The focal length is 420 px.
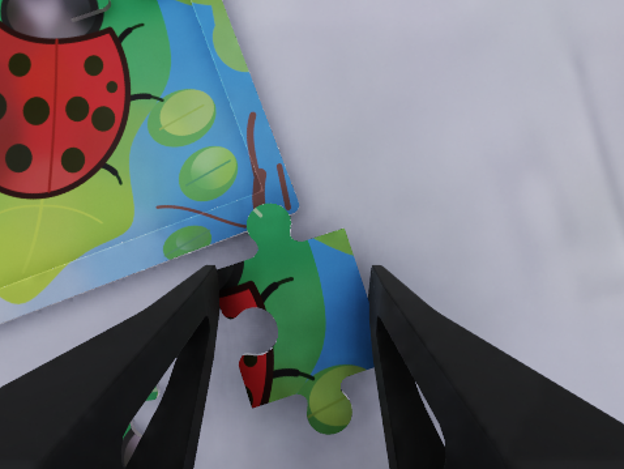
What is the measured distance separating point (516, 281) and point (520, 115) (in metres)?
0.064

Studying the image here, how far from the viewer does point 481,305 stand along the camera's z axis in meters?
0.161

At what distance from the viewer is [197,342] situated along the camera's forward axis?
0.108 meters

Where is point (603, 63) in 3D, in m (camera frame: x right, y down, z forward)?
(0.115, -0.067, 0.167)

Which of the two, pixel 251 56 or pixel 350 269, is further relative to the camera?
pixel 251 56

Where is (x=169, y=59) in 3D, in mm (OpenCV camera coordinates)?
(-53, -64, 154)

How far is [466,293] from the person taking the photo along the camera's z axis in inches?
6.34

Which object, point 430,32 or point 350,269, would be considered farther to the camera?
point 430,32

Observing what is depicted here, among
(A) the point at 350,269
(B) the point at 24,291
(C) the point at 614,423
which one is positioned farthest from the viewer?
(B) the point at 24,291

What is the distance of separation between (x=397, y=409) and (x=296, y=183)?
0.088 m

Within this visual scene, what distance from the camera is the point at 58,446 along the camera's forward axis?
4.8 centimetres

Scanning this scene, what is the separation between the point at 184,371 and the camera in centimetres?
10.4

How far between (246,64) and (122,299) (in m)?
0.097

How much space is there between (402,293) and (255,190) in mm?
78

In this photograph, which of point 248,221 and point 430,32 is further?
point 430,32

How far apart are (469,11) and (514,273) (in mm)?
103

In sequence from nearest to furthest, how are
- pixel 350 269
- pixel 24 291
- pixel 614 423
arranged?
pixel 614 423, pixel 350 269, pixel 24 291

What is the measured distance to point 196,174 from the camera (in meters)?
0.154

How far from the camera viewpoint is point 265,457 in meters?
0.154

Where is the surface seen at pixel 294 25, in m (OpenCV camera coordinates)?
(-0.007, -0.080, 0.161)

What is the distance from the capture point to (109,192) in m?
0.151

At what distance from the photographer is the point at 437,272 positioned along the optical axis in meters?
0.161

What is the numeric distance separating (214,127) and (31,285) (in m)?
0.085
